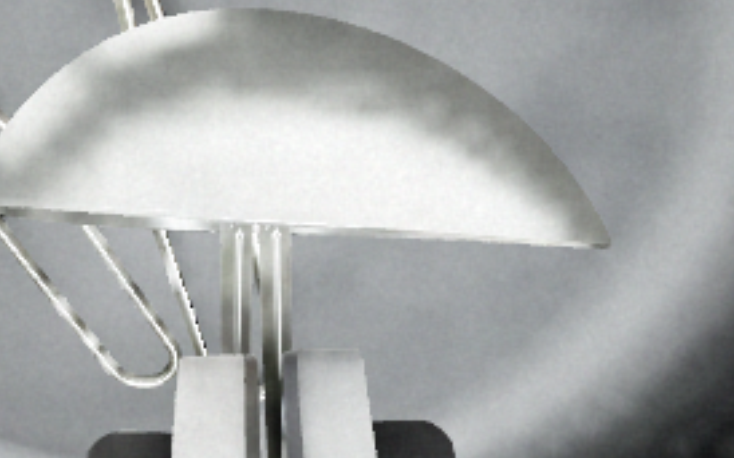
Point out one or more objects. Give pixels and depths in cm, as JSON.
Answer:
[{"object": "small steel utensil", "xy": [293, 87], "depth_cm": 5.7}]

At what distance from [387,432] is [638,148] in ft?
0.413

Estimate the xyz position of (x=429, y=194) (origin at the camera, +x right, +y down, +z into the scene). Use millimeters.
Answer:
(3, -2, 56)

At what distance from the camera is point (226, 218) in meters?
0.053

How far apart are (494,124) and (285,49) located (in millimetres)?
11

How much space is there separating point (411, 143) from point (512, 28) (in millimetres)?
138

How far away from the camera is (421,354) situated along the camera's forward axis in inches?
8.94

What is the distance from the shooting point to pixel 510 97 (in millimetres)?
198

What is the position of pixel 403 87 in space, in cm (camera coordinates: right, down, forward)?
(0.2, -0.7, 6.0)

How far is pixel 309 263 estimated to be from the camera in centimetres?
21.4

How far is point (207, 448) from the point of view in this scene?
0.082 meters

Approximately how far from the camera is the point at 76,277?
8.36 inches

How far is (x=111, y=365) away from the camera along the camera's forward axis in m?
0.222

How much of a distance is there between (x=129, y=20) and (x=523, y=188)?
0.439 feet

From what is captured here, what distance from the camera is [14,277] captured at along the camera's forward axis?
0.694ft
